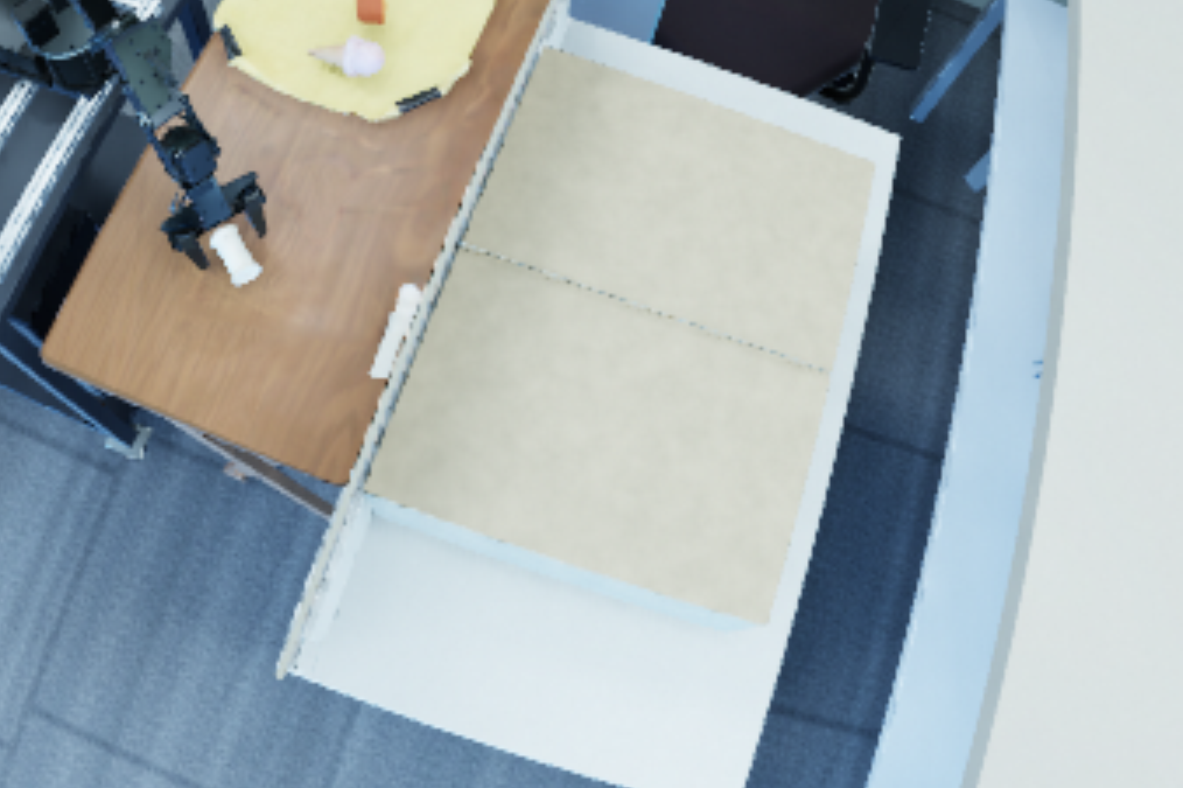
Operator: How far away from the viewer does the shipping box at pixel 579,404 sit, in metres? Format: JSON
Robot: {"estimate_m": 0.899}
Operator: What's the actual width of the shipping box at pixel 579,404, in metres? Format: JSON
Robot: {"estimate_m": 0.375}
